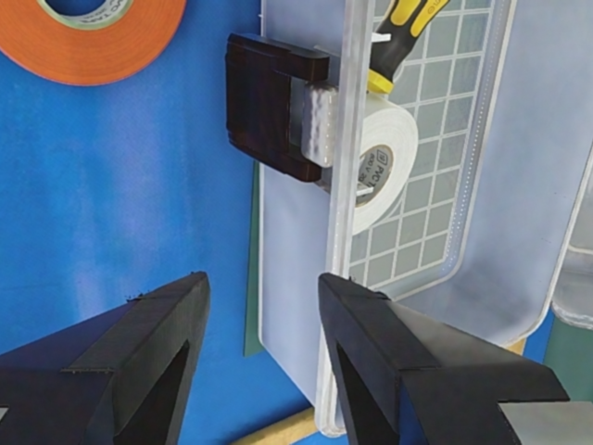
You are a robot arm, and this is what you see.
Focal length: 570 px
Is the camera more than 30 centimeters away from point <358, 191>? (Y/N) N
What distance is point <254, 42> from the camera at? The camera is 21.6 centimeters from point <254, 42>.
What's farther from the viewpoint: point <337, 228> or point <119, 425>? Point <337, 228>.
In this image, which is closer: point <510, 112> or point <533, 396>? Point <533, 396>, it seems.
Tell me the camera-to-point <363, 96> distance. About 19.4 centimeters from the camera.
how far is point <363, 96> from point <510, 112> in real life That's roughly 18.0 centimeters.
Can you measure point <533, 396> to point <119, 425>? Best guess: 6.2 centimeters.
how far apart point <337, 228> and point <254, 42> Best guess: 7.8 centimeters.
